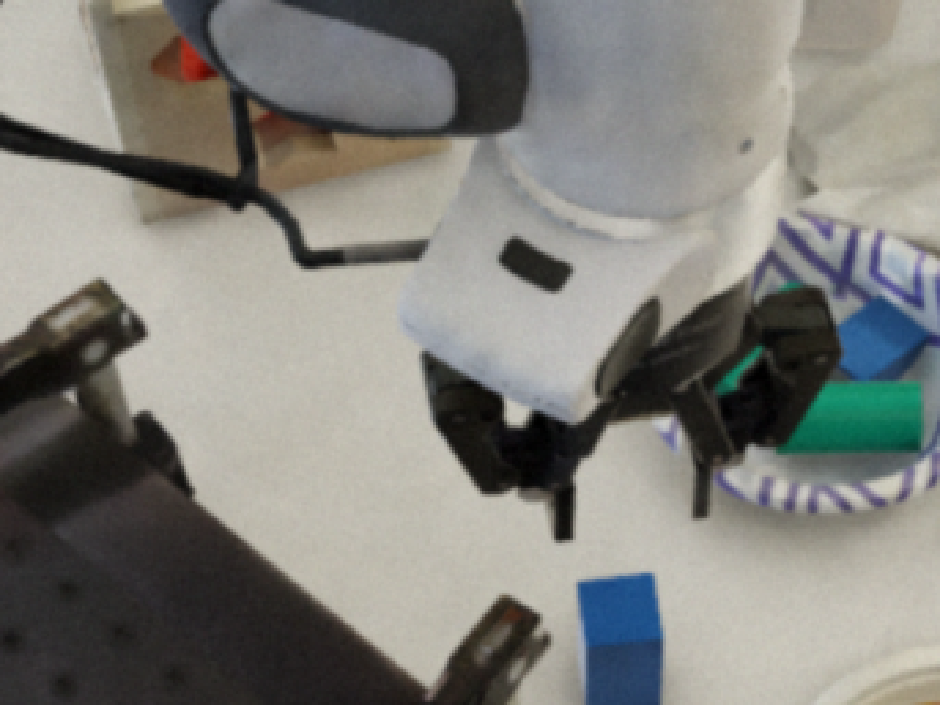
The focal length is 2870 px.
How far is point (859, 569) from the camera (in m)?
1.155
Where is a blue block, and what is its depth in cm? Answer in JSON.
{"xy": [604, 632], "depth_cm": 106.6}
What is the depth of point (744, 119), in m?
0.802
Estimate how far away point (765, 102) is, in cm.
80.8
